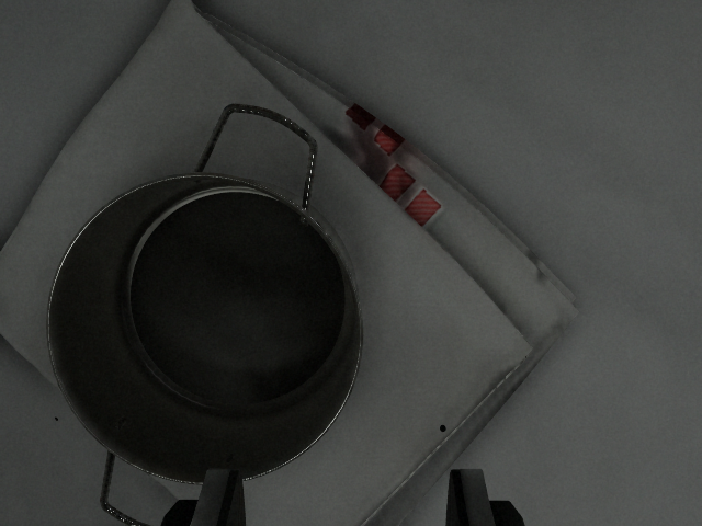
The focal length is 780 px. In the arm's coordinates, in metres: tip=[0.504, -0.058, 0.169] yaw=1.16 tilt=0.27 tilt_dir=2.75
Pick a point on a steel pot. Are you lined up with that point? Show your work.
Steel pot: at (202, 304)
Going straight down, the gripper lands at: (348, 363)
Error right in the picture ≈ -0.054 m
Error up in the picture ≈ 0.022 m
Picture right, in the arm's axes = (cos(yaw), sin(yaw)) = (cos(1.16), sin(1.16)) = (0.399, 0.917)
Picture up, in the arm's axes = (-sin(yaw), cos(yaw)) = (-0.917, 0.399)
Move = error right × picture right + error up × picture up = -0.054 × (0.399, 0.917) + 0.022 × (-0.917, 0.399) = (-0.042, -0.041) m
New position = tip + move = (0.504, -0.058) + (-0.042, -0.041) = (0.462, -0.099) m
Length of the move = √((-0.042)² + (-0.041)²) = 0.059 m
Lined up (within 0.02 m)? 0.059 ≥ 0.02, so no
